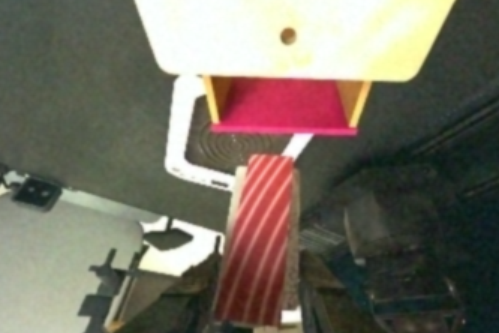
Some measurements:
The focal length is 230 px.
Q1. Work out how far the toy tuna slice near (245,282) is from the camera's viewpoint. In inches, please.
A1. approx. 3.6 inches

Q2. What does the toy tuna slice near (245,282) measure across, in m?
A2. approx. 0.024 meters

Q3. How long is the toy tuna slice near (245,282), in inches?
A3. approx. 2.9 inches

